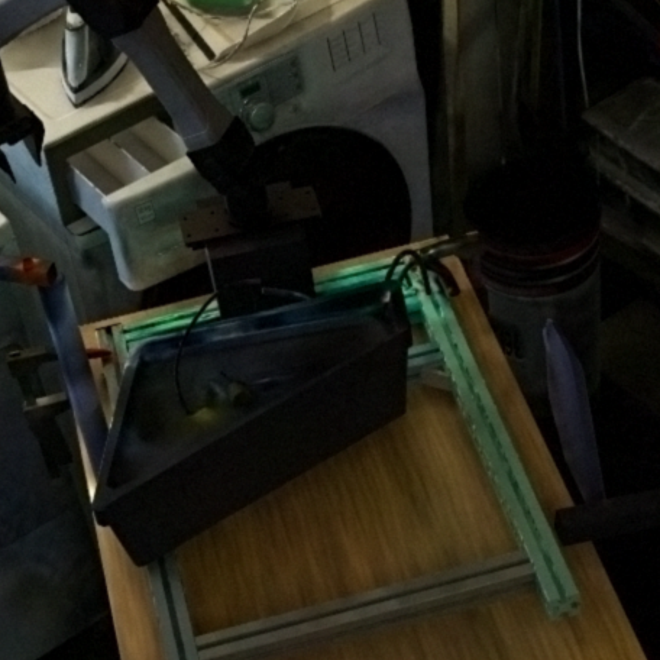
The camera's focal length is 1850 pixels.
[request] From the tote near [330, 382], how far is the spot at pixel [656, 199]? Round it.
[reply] 4 ft
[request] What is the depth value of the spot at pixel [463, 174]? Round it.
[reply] 11 ft
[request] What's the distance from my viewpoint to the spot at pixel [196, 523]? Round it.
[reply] 8 ft
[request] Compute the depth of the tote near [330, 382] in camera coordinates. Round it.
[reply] 8 ft
